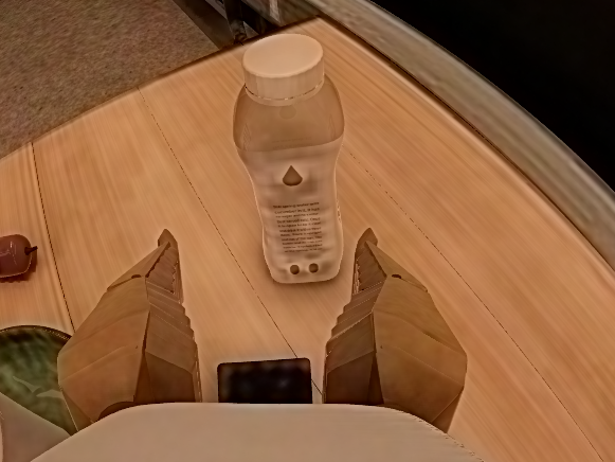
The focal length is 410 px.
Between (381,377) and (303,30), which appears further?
(303,30)

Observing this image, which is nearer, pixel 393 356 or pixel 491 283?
pixel 393 356

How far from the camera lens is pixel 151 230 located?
1.184 feet

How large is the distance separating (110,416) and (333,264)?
252mm

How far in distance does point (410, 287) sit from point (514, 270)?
26.5 cm

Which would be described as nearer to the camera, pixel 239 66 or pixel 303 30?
pixel 239 66

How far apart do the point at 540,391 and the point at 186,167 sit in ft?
1.277

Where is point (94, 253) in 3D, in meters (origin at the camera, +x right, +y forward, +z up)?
(-0.200, 0.347, -0.024)

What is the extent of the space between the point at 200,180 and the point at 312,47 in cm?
24.1

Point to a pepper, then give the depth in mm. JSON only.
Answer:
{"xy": [5, 250], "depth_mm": 305}

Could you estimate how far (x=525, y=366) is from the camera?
290mm

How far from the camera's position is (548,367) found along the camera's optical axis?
28.8cm

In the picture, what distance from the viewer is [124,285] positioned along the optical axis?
118mm

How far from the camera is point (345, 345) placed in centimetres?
9.9

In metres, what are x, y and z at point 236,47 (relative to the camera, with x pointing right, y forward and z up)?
(-0.095, 0.514, 0.252)

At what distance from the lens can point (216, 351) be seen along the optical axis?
0.303 meters

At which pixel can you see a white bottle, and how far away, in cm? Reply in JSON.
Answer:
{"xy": [290, 150], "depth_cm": 19.8}

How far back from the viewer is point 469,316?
31.5cm

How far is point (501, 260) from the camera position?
0.341 m
